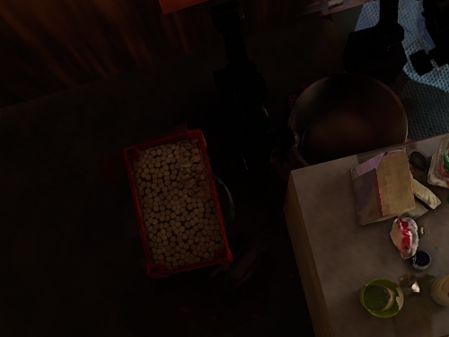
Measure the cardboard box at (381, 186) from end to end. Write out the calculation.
Physical span ≈ 13.9 cm
Opposite edges: (377, 155), (387, 219)
Span in the image = √((387 − 377)² + (219 − 155)²) = 65 px
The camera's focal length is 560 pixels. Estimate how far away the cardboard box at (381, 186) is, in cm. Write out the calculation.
Depth = focal length × physical span / span in the image = 560 × 13.9 / 65 = 119.8 cm
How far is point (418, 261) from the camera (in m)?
1.22
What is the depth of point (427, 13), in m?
1.28
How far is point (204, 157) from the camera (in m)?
1.72
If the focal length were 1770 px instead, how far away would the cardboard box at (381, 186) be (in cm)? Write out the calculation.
Depth = focal length × physical span / span in the image = 1770 × 13.9 / 65 = 378.5 cm
